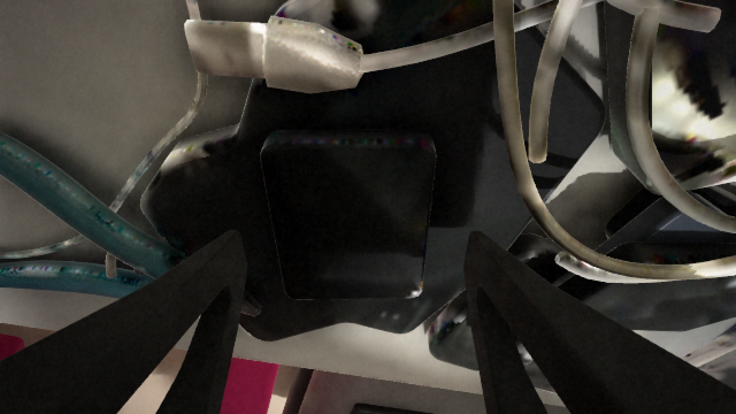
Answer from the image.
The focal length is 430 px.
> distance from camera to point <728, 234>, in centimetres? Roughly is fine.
Depth: 12 cm.
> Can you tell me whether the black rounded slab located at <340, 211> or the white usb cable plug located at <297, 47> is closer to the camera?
The white usb cable plug is closer.
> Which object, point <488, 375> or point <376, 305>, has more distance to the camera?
It's point <376, 305>.
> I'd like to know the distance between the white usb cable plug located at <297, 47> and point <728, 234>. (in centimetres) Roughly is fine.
Roughly 13 cm.
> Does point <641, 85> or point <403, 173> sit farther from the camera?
Looks like point <403, 173>.
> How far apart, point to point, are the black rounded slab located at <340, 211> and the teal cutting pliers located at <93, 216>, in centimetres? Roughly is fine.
The distance is about 7 cm.
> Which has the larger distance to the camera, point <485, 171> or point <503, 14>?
That's point <485, 171>.
